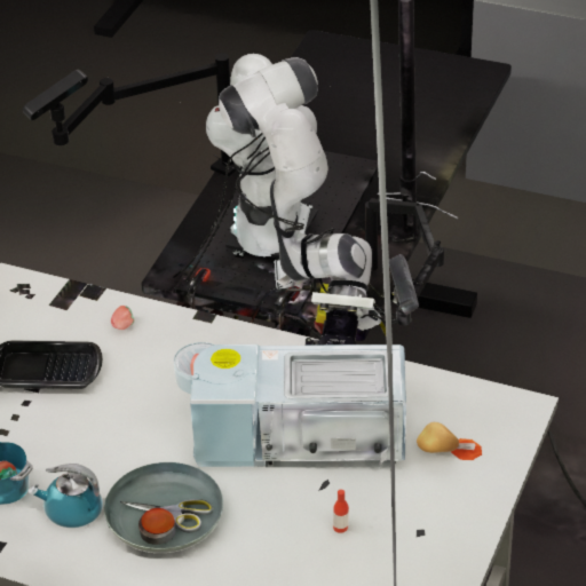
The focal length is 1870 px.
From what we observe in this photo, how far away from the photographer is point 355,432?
393.9 cm

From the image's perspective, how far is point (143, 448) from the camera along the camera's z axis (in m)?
4.099

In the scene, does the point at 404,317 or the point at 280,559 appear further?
the point at 404,317

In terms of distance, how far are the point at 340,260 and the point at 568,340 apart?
62.30 inches

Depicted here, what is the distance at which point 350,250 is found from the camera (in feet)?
13.463

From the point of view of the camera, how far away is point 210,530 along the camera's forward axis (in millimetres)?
3856

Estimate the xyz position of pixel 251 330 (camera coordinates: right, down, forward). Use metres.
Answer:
(-0.098, 0.087, 4.394)

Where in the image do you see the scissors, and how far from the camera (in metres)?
(174, 508), 3.932 metres

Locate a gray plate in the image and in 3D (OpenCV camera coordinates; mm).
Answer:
[144, 481], at (-317, 403, 4006)

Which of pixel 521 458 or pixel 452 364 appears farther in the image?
pixel 452 364

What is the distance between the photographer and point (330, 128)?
4993 mm

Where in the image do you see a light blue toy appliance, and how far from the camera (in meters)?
[234,383], 3.942 meters

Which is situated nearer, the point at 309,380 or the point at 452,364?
the point at 309,380

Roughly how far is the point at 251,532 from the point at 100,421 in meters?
0.483

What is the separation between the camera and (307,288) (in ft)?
14.491

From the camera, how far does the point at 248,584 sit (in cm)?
379.0

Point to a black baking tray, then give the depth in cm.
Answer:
[66,363], 431.5 cm

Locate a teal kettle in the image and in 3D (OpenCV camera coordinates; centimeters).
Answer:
(82, 507), at (-43.7, 44.7, 389.7)

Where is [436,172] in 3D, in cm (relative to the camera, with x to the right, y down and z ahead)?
(37.1, -31.2, 483.2)

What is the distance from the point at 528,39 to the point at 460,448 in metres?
2.011

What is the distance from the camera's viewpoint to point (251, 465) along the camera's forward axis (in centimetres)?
403.9

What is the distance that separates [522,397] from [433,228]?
1781mm
